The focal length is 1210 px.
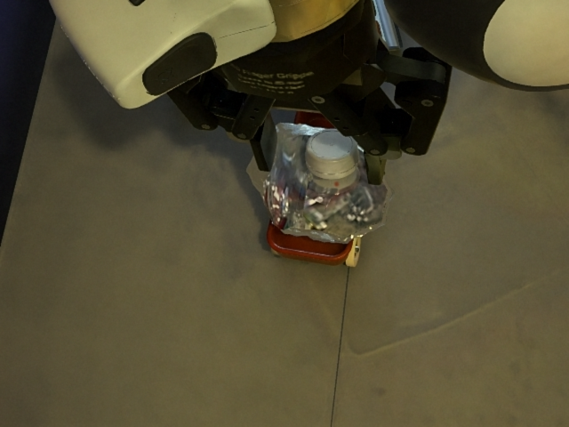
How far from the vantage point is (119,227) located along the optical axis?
2.461 feet

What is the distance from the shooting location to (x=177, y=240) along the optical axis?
2.429 ft

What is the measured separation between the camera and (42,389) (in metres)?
0.711

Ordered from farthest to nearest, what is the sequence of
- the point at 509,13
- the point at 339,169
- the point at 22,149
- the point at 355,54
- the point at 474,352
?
1. the point at 22,149
2. the point at 474,352
3. the point at 339,169
4. the point at 355,54
5. the point at 509,13

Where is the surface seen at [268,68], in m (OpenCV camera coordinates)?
(-0.007, -0.060, 0.498)

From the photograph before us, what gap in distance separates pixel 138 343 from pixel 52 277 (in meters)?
0.073

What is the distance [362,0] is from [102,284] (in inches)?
12.24

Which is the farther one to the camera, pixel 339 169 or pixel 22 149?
pixel 22 149

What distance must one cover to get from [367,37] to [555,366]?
0.254m

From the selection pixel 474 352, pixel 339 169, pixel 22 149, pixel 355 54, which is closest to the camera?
pixel 355 54

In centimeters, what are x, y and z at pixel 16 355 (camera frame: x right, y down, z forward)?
(-16.0, 8.5, 72.2)

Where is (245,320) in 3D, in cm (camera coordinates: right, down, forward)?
(-2.3, 6.3, 71.2)

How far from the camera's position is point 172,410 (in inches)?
27.33

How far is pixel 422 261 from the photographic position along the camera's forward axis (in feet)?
2.336

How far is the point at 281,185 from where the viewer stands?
2.188 ft

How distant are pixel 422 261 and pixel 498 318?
0.056 metres

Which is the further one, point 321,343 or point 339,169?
point 321,343

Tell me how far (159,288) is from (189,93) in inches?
7.13

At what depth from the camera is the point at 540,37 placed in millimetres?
330

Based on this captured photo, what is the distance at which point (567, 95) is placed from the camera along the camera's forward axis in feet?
2.448

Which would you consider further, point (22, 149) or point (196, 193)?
point (22, 149)

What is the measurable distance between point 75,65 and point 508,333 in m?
0.338

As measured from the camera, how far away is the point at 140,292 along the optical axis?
0.729 m
